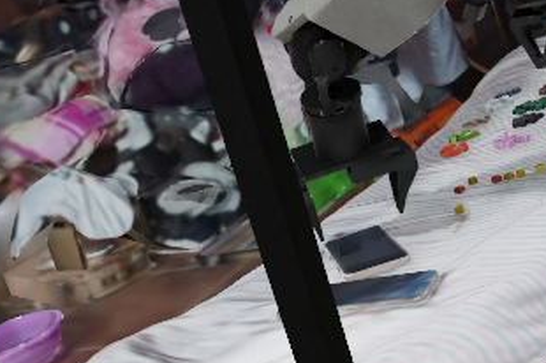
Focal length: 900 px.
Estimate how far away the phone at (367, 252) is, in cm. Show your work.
Actual span ≈ 7.6 cm
Edge pixels: (333, 264), (397, 242)
Apparent span = √((397 − 333)² + (264 − 242)²) = 68 px
Distance = focal length × actual span / apparent span = 900 × 7.6 / 68 = 100.6 cm
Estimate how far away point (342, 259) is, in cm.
101.4
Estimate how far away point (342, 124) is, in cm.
89.8
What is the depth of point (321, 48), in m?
0.839
